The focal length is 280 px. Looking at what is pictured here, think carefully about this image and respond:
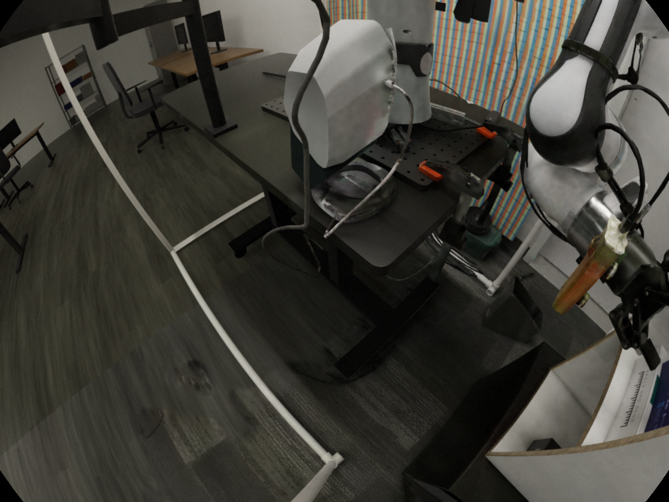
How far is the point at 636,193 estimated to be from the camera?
17.0cm

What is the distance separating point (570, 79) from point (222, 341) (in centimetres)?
135.8

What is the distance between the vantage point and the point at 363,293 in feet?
3.767

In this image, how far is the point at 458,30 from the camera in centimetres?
84.8

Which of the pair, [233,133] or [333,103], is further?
[233,133]

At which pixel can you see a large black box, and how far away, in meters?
(509,389), 0.596 meters

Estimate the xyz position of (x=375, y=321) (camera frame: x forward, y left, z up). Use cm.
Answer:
(106.8, -16.2, -28.3)

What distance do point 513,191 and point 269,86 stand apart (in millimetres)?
1169

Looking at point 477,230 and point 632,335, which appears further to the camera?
point 477,230

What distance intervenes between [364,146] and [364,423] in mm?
1005

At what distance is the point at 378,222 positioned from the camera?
346 mm

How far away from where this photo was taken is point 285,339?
1.153m

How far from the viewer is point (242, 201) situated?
1725 millimetres

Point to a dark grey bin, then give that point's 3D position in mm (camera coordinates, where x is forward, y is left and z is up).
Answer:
[526, 314], at (931, -795, -261)

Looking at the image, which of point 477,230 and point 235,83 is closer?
point 235,83

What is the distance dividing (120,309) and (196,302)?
0.533 meters

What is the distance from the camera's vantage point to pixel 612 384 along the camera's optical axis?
0.245 m

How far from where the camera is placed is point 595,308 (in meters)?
1.107

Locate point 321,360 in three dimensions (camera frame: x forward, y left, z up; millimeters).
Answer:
(1090, 56, -458)
